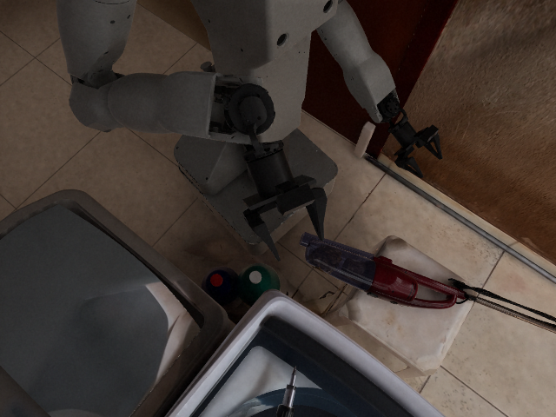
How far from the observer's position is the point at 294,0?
2.120 ft

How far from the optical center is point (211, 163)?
143.9 cm

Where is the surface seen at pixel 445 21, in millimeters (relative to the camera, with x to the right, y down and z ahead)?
(476, -533, 1097)

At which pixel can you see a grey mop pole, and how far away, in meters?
(360,153), 1.838 meters

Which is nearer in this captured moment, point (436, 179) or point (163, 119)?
point (163, 119)

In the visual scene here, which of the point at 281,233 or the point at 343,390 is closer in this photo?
the point at 343,390

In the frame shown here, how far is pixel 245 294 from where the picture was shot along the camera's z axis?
1.390 metres

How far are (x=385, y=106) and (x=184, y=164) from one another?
0.781 meters

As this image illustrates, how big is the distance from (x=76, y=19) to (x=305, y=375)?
0.704 metres

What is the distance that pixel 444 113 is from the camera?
1371 millimetres

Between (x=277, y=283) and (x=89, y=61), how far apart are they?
39.03 inches

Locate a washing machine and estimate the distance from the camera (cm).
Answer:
(288, 310), 76.9 cm

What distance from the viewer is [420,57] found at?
4.102 ft

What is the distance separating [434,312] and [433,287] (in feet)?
0.291

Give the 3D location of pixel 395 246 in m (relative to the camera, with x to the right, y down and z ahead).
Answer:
(0.376, 0.121, 1.233)

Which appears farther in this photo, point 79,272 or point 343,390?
point 79,272

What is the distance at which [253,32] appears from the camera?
70.0cm

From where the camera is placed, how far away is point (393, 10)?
1187 millimetres

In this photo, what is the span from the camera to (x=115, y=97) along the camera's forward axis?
0.670m
